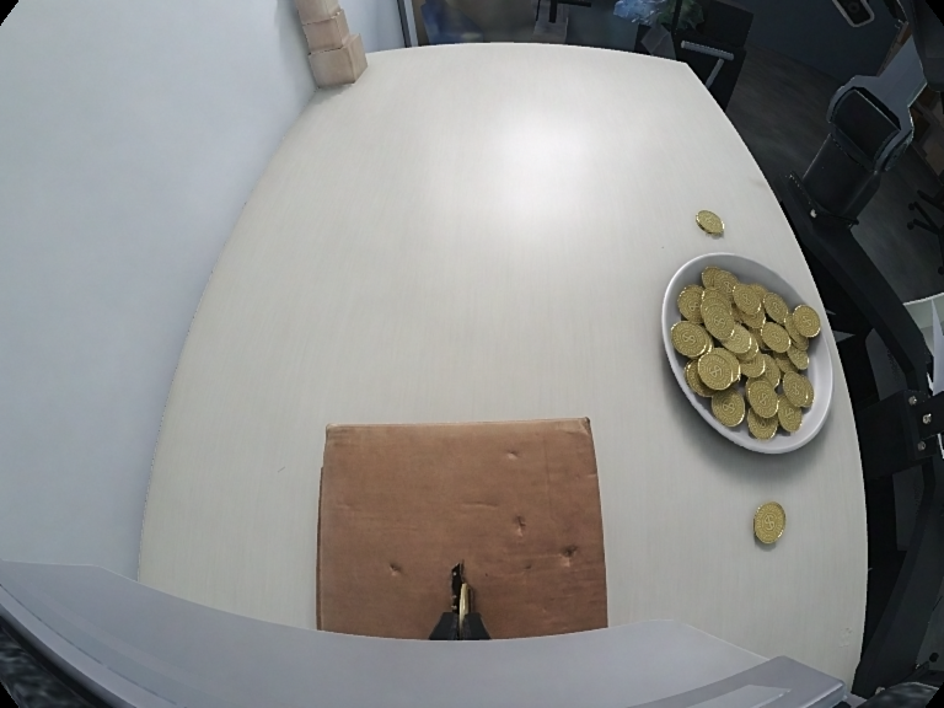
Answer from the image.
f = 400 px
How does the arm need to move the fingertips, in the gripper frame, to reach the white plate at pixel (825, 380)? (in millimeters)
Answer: right by 343; up by 82; forward by 146
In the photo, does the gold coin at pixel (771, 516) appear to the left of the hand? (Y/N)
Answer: N
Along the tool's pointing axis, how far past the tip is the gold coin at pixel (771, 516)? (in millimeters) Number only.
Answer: 113
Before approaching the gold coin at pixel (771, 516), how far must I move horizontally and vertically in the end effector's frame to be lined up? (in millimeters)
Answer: right by 247; down by 25
